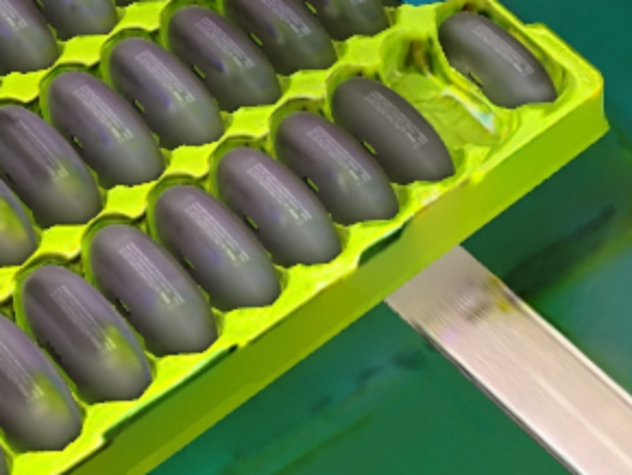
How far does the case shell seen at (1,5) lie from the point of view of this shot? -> about 66.5cm
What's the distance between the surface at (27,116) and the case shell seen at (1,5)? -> about 6.1cm
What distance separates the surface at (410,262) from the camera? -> about 63.2cm
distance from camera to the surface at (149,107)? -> about 64.9cm
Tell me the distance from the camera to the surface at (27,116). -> about 63.4cm
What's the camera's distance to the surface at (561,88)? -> about 67.0cm
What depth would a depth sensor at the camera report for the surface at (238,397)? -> about 59.9cm
